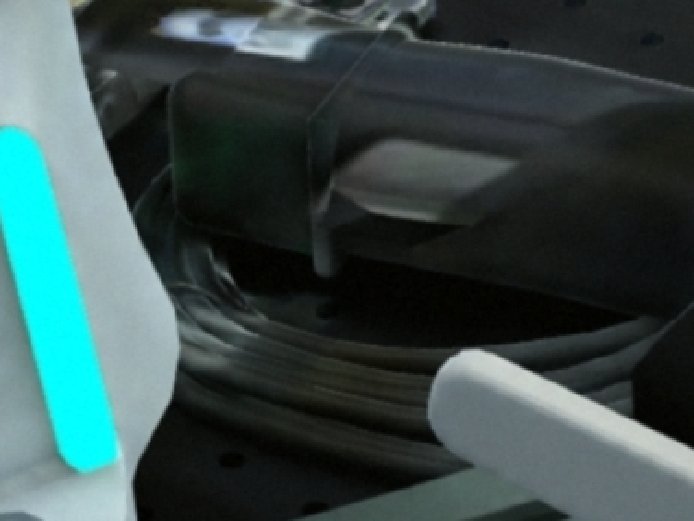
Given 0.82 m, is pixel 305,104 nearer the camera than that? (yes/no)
No
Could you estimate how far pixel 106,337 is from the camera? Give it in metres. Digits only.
0.934
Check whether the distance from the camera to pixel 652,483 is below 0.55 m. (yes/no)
No
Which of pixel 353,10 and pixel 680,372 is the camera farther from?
pixel 353,10
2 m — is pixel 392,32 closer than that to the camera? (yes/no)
Yes
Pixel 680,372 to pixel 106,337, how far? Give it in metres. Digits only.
0.134
